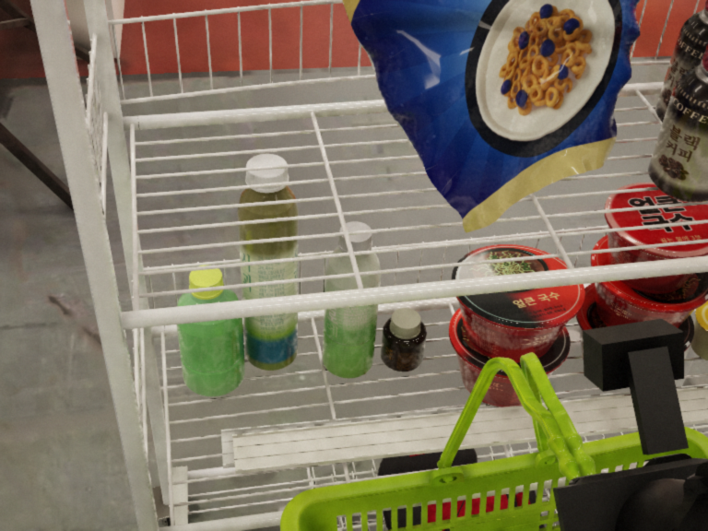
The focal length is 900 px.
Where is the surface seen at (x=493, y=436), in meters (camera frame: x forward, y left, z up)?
(0.888, -0.137, -0.168)

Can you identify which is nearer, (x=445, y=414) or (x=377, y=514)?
(x=377, y=514)

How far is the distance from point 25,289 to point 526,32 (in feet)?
3.779

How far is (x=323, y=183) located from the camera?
5.942 feet

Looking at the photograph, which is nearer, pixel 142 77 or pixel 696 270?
pixel 696 270

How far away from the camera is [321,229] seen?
1.707m

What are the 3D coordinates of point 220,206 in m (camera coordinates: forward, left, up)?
(0.727, 0.107, 0.047)

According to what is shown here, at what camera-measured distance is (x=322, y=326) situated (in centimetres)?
151.8

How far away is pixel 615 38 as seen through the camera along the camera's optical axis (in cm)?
68.6

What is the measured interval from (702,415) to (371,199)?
0.961m

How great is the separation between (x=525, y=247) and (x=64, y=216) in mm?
1066

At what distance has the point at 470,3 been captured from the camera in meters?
0.619

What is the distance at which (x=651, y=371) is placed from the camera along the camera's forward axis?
42.6cm

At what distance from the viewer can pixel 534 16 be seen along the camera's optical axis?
65.4 cm

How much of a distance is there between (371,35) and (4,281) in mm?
1147

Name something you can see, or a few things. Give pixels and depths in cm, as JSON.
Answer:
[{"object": "green basket", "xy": [311, 508], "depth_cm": 67.9}, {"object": "price rail", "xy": [277, 454], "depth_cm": 85.9}, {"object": "snack rack", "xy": [144, 321], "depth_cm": 62.2}]

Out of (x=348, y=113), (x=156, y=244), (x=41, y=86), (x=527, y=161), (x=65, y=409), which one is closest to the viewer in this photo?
(x=527, y=161)

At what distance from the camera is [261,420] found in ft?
4.481
